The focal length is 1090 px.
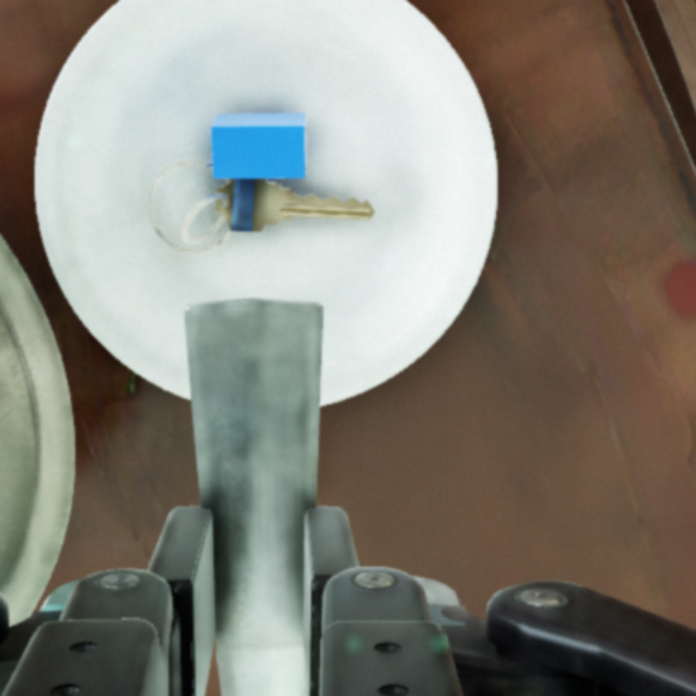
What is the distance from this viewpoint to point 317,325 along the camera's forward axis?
0.534ft

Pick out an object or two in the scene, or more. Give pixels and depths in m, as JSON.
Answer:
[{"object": "key", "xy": [244, 200], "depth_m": 0.342}, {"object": "blue toy brick", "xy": [275, 158], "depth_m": 0.326}]

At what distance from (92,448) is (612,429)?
0.586 feet

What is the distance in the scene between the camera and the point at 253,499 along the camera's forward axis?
167 mm

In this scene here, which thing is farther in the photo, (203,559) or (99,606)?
(203,559)

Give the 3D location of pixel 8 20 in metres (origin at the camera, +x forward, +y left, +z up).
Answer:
(0.335, 0.107, 0.103)

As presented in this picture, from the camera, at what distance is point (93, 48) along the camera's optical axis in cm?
30.6

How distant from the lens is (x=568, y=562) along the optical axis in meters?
0.391

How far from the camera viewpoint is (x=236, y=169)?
1.071 ft

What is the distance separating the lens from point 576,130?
35.2cm

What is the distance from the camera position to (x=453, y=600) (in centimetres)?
13.9

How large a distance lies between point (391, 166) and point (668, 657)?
0.256 m

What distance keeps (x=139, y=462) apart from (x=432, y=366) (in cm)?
10.6

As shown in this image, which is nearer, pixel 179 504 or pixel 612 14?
pixel 612 14

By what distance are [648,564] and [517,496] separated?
0.054 metres

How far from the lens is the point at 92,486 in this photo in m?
0.377

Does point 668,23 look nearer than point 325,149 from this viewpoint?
No

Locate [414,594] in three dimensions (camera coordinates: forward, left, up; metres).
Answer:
(0.125, -0.007, -0.028)
